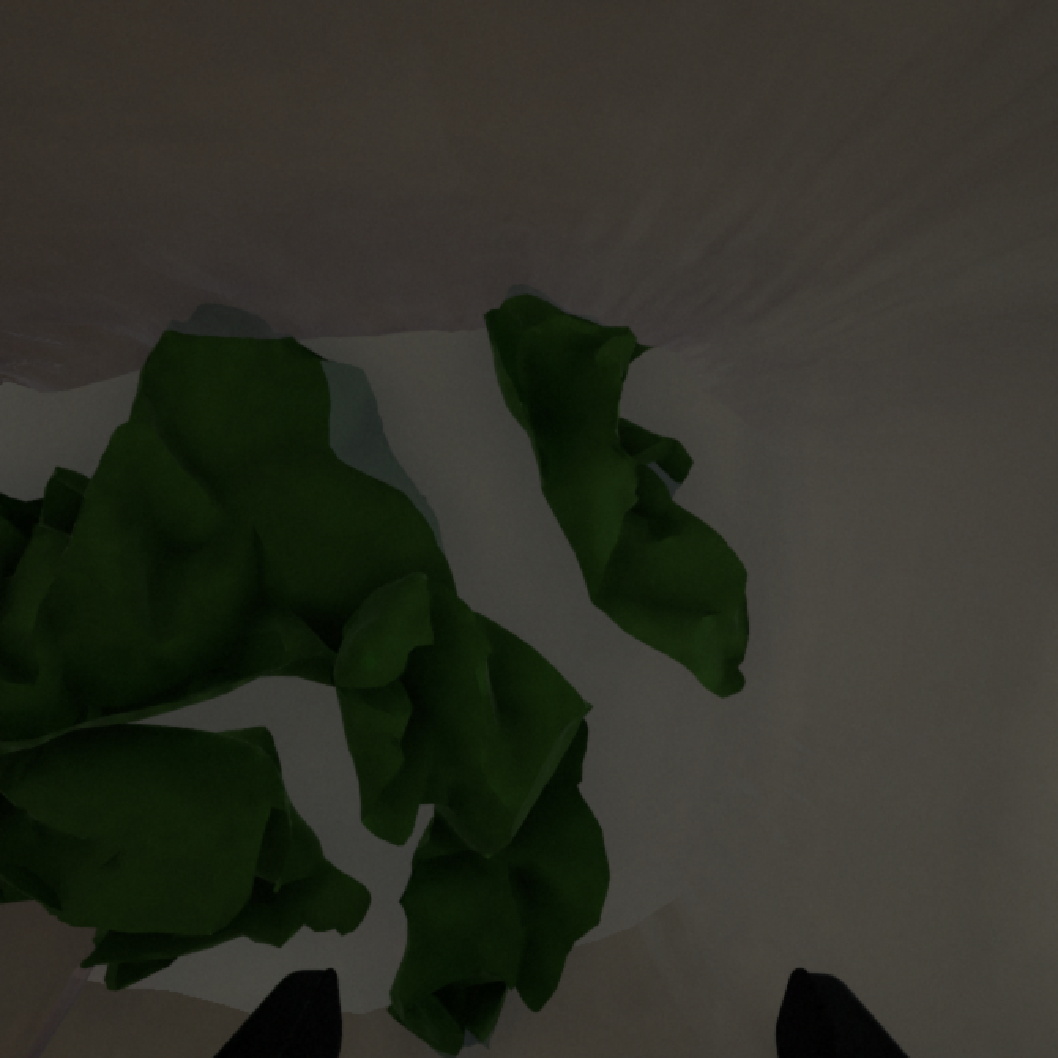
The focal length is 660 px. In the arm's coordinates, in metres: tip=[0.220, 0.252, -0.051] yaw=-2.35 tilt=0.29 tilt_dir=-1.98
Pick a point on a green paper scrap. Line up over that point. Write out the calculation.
Green paper scrap: pixel (494, 899)
Where the gripper would land: (486, 820)
Error right in the picture ~ 0.000 m
Error up in the picture ~ -0.013 m
Picture right, in the arm's axes = (cos(yaw), sin(yaw)) = (cos(-2.35), sin(-2.35)) = (-0.703, -0.711)
Picture up, in the arm's axes = (-sin(yaw), cos(yaw)) = (0.711, -0.703)
Move = error right * picture right + error up * picture up = 0.000 * (-0.703, -0.711) + (-0.013) * (0.711, -0.703) = (-0.009, 0.009) m
New position = tip + move = (0.220, 0.252) + (-0.009, 0.009) = (0.211, 0.261) m
Distance to move = sqrt((-0.009)**2 + 0.009**2) = 0.013 m
Lined up before the move (within 0.02 m)? 0.013 < 0.02, so yes
